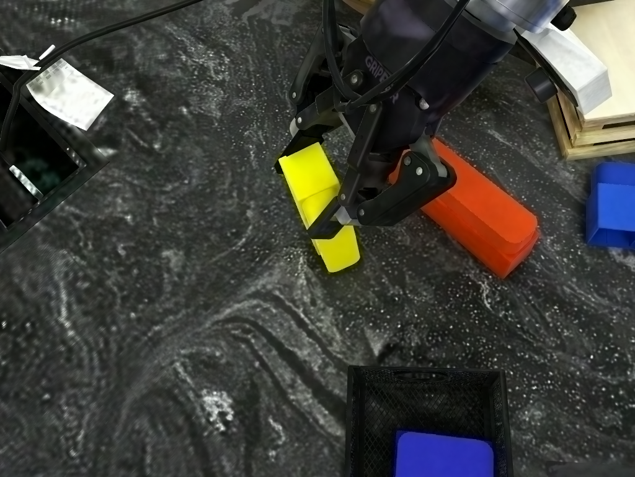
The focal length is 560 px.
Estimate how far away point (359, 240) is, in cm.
47.1
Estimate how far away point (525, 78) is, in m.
0.345
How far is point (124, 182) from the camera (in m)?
0.531
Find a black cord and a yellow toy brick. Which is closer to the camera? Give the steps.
Black cord: pixel (170, 9), depth ~ 57.3 cm
Yellow toy brick: pixel (307, 173), depth ~ 38.8 cm
Comparison: 38.8 < 57.3
Answer: yellow toy brick
